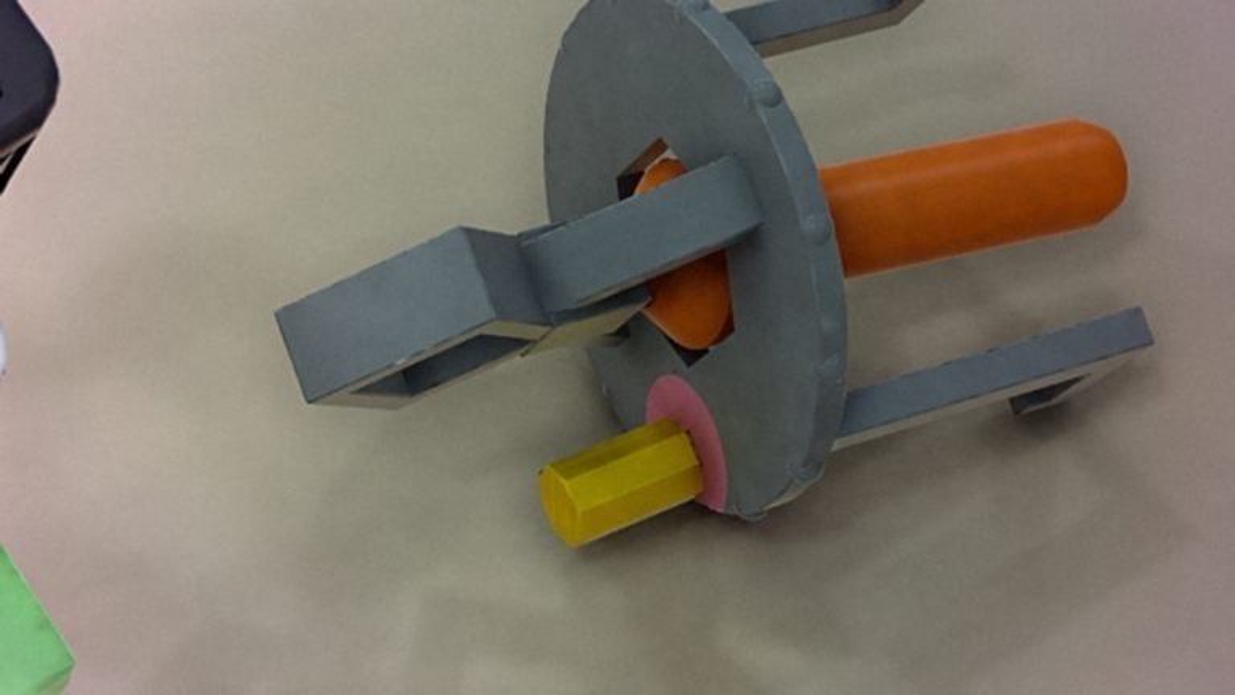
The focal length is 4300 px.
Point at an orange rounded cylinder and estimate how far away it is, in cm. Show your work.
Pixel: (875, 235)
Edge pixels: (965, 138), (989, 249)
Size in the image = √((989 − 965)² + (249 − 138)²) = 114 px
True size ≈ 1.4 cm
Distance = focal length × true size ÷ size in the image = 4300 × 1.4 ÷ 114 = 52.8 cm
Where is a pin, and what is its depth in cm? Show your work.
Pixel: (658, 483)
Edge pixels: (547, 512), (696, 450)
Size in the image = √((696 − 547)² + (512 − 450)²) = 161 px
True size ≈ 1.9 cm
Distance = focal length × true size ÷ size in the image = 4300 × 1.9 ÷ 161 = 50.7 cm
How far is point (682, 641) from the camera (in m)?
0.51
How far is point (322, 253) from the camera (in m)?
0.56
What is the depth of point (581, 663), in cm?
50.8
